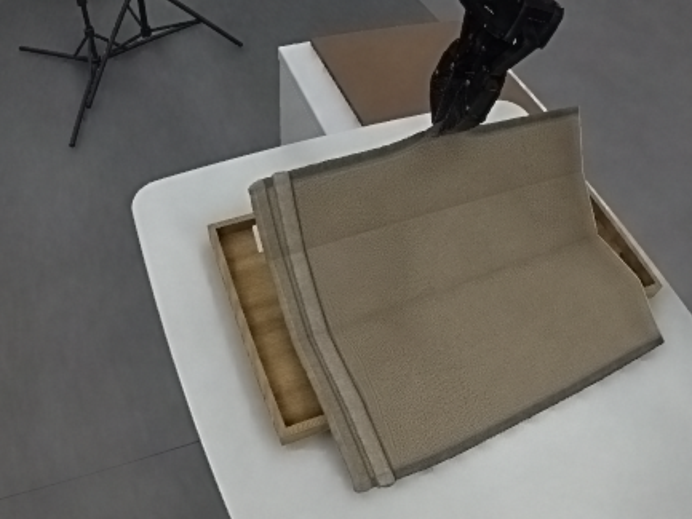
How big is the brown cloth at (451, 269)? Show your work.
True size ≈ 31.2 cm
Edges: (404, 138), (509, 427)
Size in the image = √((509 − 404)² + (427 − 138)²) = 307 px
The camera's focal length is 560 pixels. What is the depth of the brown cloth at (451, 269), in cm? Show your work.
Depth = focal length × true size / size in the image = 560 × 31.2 / 307 = 56.9 cm
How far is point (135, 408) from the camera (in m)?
1.26
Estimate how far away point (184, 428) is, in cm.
125.9
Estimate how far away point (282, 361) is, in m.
0.55
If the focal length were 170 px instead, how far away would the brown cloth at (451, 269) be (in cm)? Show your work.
Depth = focal length × true size / size in the image = 170 × 31.2 / 307 = 17.3 cm
